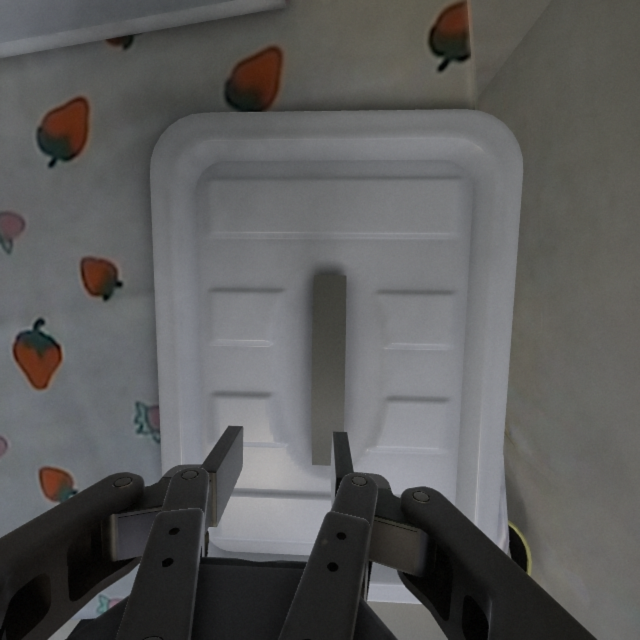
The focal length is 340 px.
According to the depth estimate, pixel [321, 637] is 6 cm from the camera.
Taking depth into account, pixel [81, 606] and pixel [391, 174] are 25 cm apart.
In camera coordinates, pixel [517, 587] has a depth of 7 cm.
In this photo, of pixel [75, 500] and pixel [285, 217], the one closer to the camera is pixel [75, 500].
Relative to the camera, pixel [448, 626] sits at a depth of 9 cm.
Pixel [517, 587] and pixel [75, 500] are 11 cm apart.
